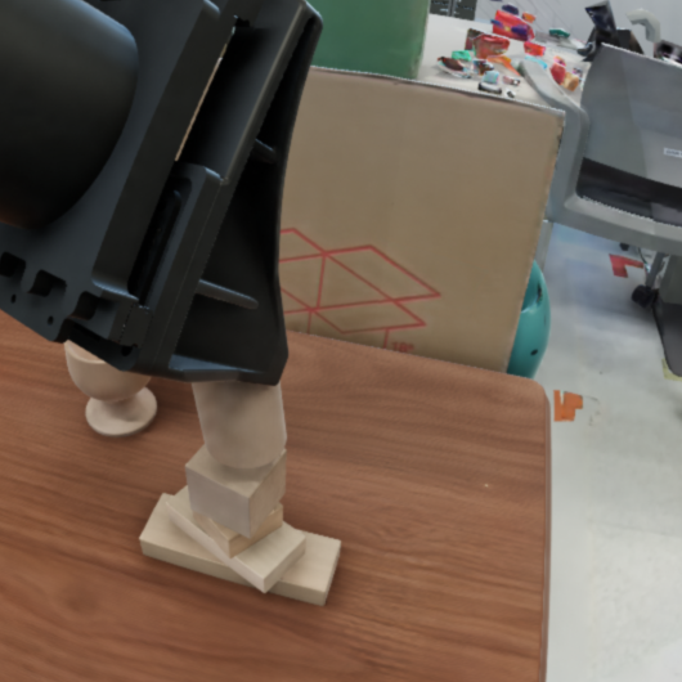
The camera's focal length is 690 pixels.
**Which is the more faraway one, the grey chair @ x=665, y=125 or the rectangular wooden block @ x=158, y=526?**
My answer is the grey chair.

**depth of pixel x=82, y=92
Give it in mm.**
129 millimetres, roughly.

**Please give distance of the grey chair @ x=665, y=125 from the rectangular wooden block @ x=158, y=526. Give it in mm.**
Close to 1262 millimetres.

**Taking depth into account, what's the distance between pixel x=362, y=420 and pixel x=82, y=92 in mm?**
They're about 283 millimetres apart.

